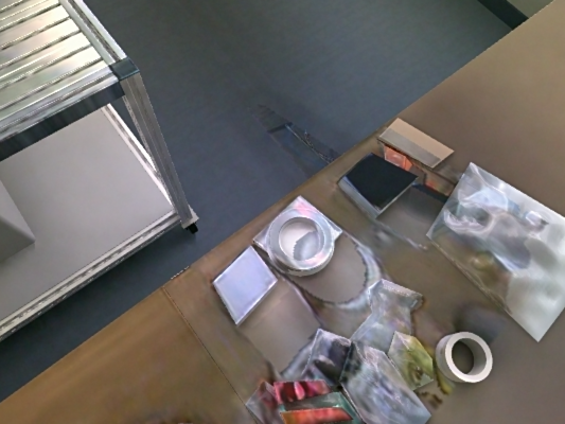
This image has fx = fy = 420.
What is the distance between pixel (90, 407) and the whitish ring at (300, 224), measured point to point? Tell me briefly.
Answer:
Just about 42.4 centimetres.
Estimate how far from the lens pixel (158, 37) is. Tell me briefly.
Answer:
Looks like 183.1 centimetres.
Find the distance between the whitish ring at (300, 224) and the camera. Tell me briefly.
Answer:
71.9 centimetres.
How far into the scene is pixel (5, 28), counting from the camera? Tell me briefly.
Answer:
Pixel (5, 28) sits about 76.7 centimetres away.
